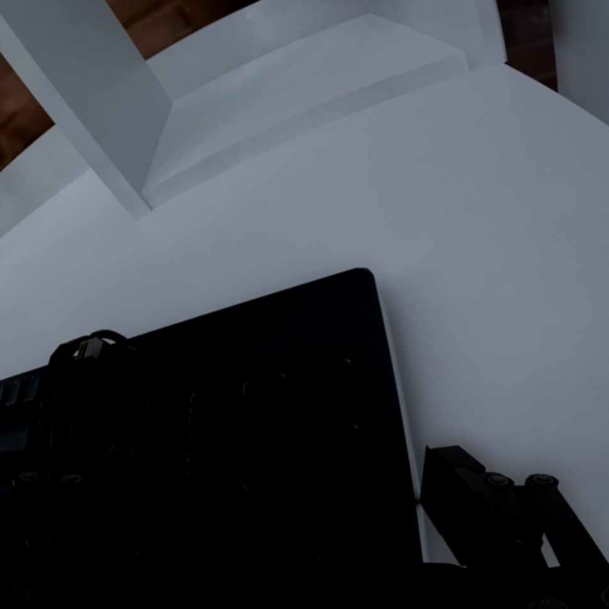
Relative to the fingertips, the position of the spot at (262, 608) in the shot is lower.
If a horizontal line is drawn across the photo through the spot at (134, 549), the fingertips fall above it.
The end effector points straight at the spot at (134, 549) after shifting 5.0 centimetres left and 3.5 centimetres down.
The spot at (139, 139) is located 30.9 centimetres from the end effector's fingertips.
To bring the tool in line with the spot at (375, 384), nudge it right.
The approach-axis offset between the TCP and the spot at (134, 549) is 1.0 centimetres.
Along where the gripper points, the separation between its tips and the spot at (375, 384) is 1.1 centimetres.
